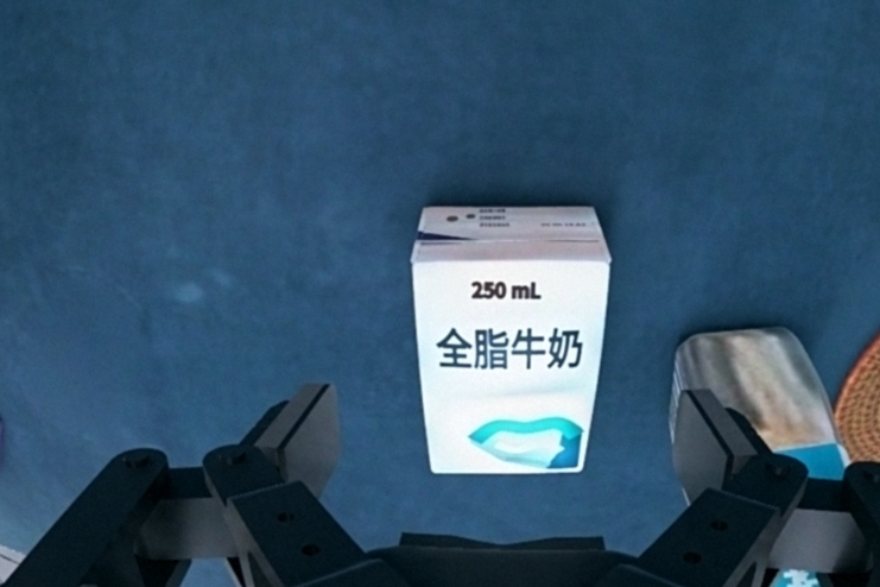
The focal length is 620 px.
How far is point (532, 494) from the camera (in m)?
0.32
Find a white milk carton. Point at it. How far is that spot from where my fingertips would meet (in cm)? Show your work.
Where the fingertips would meet: at (507, 415), depth: about 15.3 cm
White milk carton: at (529, 330), depth: about 20.6 cm
Forward = object depth - fingertip depth = 20.6 - 15.3 = 5.3 cm
Right of the fingertips: about 0.9 cm
Down from the fingertips: about -1.5 cm
Total distance = sqrt(forward^2 + right^2 + down^2) = sqrt(5.3^2 + 0.9^2 + (-1.5)^2) = 5.6 cm
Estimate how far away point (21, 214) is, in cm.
23.7
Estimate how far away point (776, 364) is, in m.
0.23
